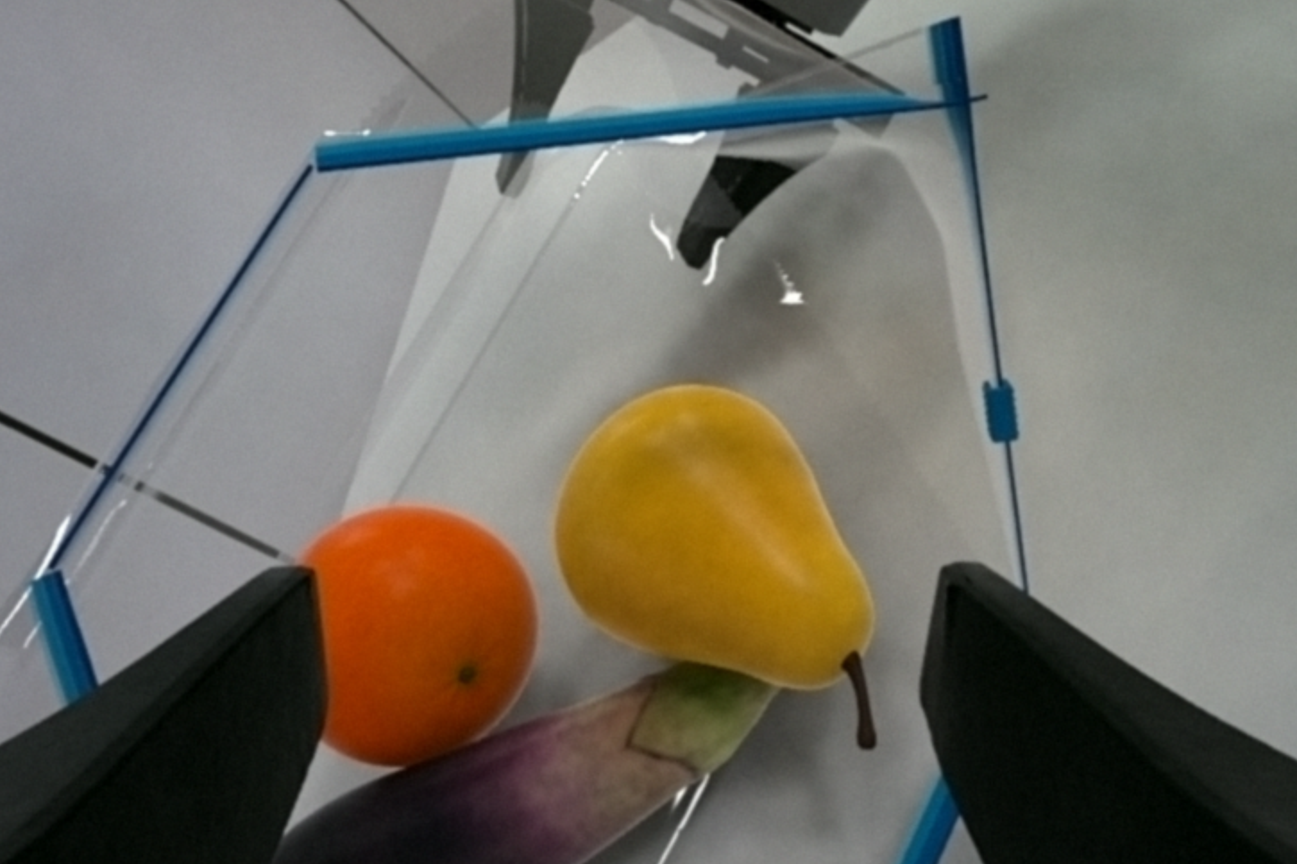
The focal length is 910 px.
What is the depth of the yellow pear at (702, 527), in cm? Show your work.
True size ≈ 7.9 cm
Edge pixels: (570, 468), (872, 603)
Apparent size = √((872 - 570)² + (603 - 468)²) = 331 px
Depth = focal length × true size / apparent size = 910 × 7.9 / 331 = 21.7 cm
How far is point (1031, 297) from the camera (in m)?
0.278
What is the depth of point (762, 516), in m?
0.210
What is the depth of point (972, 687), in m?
0.104
